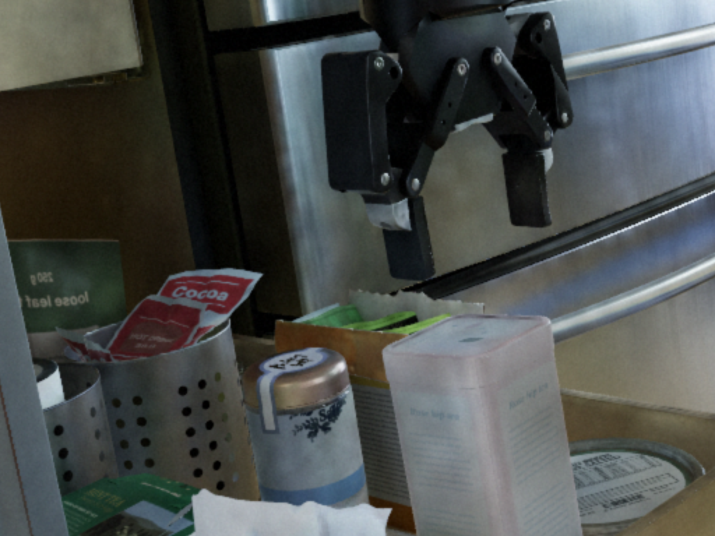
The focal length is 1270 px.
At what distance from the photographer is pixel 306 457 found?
2.532ft

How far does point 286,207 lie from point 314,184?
2.9cm

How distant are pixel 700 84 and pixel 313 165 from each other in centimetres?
54.5

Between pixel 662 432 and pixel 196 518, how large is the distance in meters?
0.314

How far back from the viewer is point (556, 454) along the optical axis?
2.001 ft

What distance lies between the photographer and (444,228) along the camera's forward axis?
1.131 meters

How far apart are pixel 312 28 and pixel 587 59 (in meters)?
0.268

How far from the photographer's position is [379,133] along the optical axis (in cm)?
52.4

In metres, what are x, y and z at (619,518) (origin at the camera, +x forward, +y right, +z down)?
(0.671, 0.139, 0.133)

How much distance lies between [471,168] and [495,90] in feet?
1.840

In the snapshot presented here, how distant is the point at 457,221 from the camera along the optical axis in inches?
44.85

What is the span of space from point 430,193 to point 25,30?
361 millimetres

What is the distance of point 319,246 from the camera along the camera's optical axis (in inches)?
41.44

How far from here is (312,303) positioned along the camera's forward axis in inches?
41.61

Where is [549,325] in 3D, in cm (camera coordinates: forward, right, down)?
(60.5, 9.2, 2.8)

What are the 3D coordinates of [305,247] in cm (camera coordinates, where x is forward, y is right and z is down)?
(104.7, -4.2, -1.7)

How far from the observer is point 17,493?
579mm

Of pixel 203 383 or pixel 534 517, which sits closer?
pixel 534 517

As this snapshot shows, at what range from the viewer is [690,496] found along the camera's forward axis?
64.3cm
